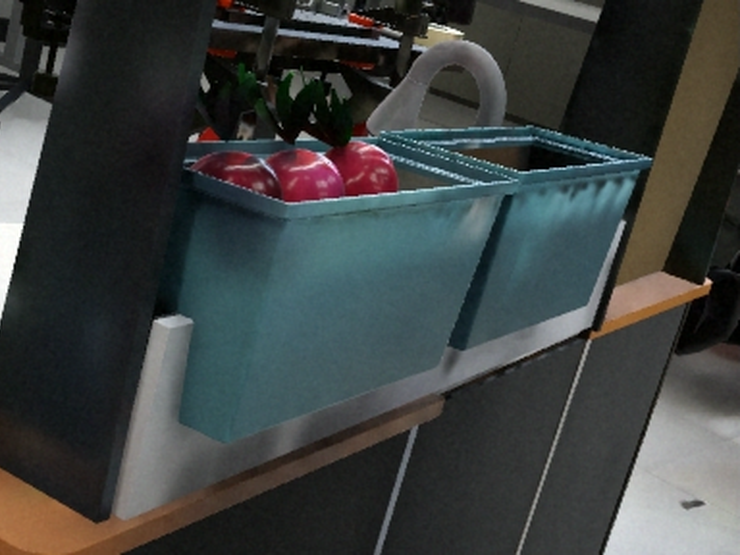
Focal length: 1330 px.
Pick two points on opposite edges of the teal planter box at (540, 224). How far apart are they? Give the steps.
True size ≈ 14.8 cm
Opposite edges: (509, 127), (569, 311)
Apparent size = √((569 - 509)² + (311 - 127)²) = 194 px
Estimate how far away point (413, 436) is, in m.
0.91
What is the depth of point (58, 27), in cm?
135.5
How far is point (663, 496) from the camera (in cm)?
243.1
